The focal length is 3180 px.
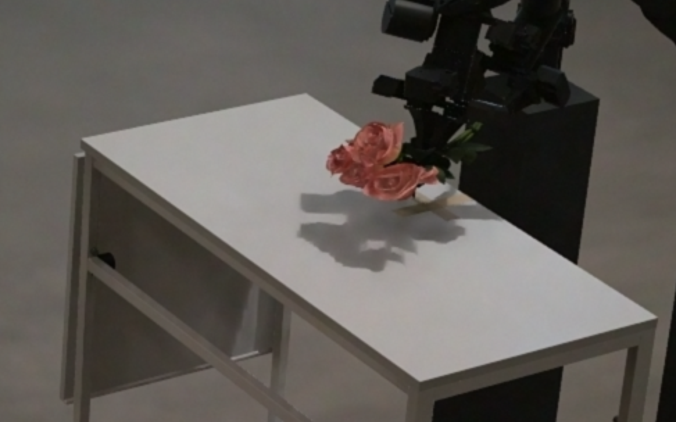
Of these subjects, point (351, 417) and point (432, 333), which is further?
point (351, 417)

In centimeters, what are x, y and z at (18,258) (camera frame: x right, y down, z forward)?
(-58.4, 8.8, 581.1)

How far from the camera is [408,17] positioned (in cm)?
427.1

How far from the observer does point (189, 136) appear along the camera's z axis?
455.6 centimetres

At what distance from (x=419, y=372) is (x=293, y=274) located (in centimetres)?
29.6

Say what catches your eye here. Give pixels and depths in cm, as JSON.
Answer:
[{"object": "pink rose bouquet", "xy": [375, 164], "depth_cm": 423.6}]

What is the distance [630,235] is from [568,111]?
1375 millimetres

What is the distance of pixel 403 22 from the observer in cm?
427.2

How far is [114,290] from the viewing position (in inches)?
178.54

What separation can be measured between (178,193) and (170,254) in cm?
34.1

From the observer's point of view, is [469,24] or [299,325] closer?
[469,24]

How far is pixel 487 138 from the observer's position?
483.7 centimetres

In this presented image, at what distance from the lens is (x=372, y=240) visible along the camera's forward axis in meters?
4.299

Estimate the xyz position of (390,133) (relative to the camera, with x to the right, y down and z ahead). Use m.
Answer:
(0.070, -0.102, 4.230)

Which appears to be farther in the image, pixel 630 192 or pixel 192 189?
pixel 630 192

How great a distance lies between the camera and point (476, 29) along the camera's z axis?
14.098ft

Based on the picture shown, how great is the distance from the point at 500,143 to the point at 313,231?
59.1cm

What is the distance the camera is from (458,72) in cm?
429.4
